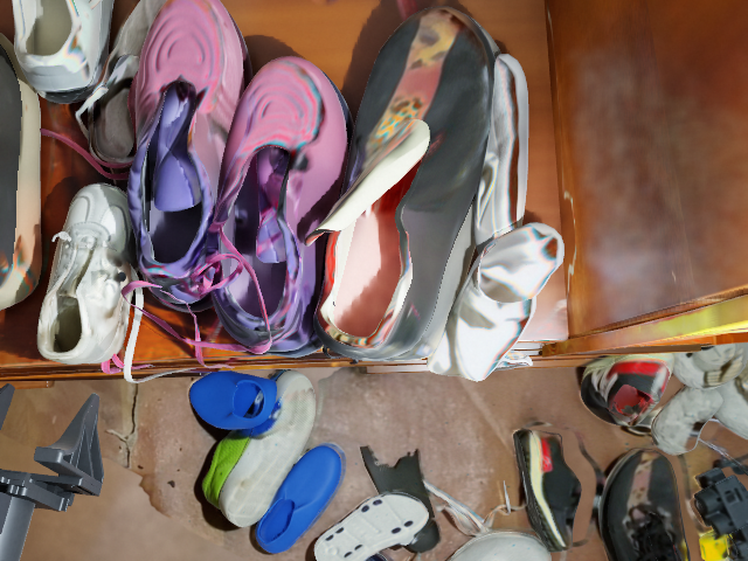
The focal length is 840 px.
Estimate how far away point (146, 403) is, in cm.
144.9
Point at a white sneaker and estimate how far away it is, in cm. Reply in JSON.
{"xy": [75, 333], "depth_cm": 78.2}
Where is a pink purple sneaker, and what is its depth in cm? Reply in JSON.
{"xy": [163, 206], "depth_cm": 72.9}
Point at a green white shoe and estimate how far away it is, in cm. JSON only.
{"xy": [247, 456], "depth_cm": 136.3}
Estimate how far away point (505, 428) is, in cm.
142.3
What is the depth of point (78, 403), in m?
1.453
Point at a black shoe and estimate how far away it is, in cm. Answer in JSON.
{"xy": [556, 489], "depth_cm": 133.9}
